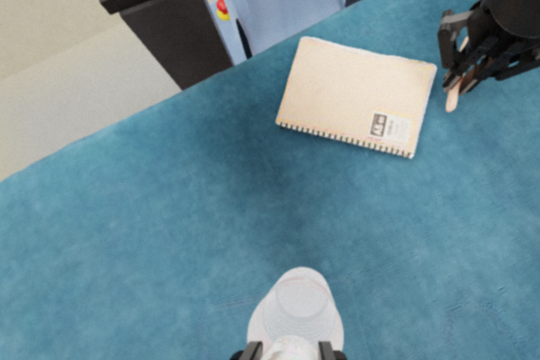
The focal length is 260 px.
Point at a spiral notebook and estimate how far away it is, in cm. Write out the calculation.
Position in the image: (382, 98)
Edge pixels: (287, 79), (424, 112)
Size in pixels = √((424 - 287)² + (112 - 79)²) = 141 px
Actual size ≈ 21.3 cm
Distance = focal length · actual size / size in pixels = 260 · 21.3 / 141 = 39.3 cm
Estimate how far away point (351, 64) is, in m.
0.40
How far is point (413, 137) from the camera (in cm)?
37.8
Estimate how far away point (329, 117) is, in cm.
38.6
